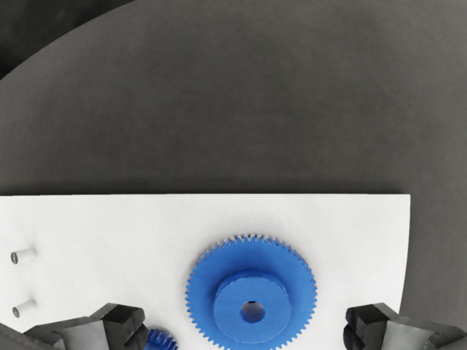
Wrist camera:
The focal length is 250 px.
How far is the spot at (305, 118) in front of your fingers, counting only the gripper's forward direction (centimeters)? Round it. 4 cm
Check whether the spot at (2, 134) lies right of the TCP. no
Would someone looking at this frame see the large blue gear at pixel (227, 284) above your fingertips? yes
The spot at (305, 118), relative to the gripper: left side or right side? right
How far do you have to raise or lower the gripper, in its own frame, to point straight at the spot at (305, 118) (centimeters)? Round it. up: 9 cm
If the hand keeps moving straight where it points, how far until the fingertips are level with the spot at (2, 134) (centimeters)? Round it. 4 cm
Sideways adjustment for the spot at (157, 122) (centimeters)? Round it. left: 5 cm
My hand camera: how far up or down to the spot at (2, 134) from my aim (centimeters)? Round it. up: 10 cm
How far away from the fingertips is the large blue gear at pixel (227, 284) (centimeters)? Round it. 2 cm
